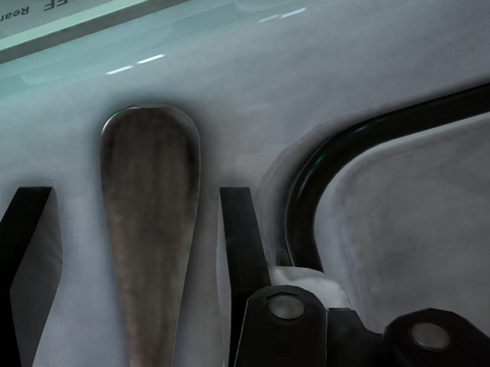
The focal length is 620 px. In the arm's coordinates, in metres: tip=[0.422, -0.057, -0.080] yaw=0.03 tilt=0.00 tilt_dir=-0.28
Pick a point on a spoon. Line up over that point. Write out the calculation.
Spoon: pixel (157, 187)
Spot straight below the gripper: (141, 205)
Error right in the picture ≈ 0.004 m
Error up in the picture ≈ 0.005 m
Picture right, in the arm's axes = (cos(yaw), sin(yaw)) = (cos(0.03), sin(0.03)) = (1.000, 0.030)
Picture up, in the arm's axes = (-sin(yaw), cos(yaw)) = (-0.030, 1.000)
Move = error right × picture right + error up × picture up = 0.004 × (1.000, 0.030) + 0.005 × (-0.030, 1.000) = (0.004, 0.005) m
Target = tip + move = (0.422, -0.057) + (0.004, 0.005) = (0.426, -0.052) m
Distance to move = √(0.004² + 0.005²) = 0.006 m
Lined up to begin with (within 0.02 m)? 0.006 < 0.02, so yes
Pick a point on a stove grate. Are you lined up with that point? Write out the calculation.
Stove grate: pixel (418, 117)
Spot straight below the gripper: (141, 205)
Error right in the picture ≈ 0.063 m
Error up in the picture ≈ 0.020 m
Picture right, in the arm's axes = (cos(yaw), sin(yaw)) = (cos(0.03), sin(0.03)) = (1.000, 0.030)
Picture up, in the arm's axes = (-sin(yaw), cos(yaw)) = (-0.030, 1.000)
Move = error right × picture right + error up × picture up = 0.063 × (1.000, 0.030) + 0.020 × (-0.030, 1.000) = (0.062, 0.022) m
Target = tip + move = (0.422, -0.057) + (0.062, 0.022) = (0.484, -0.035) m
Distance to move = √(0.062² + 0.022²) = 0.066 m
Lined up (within 0.02 m)? 0.066 ≥ 0.02, so no
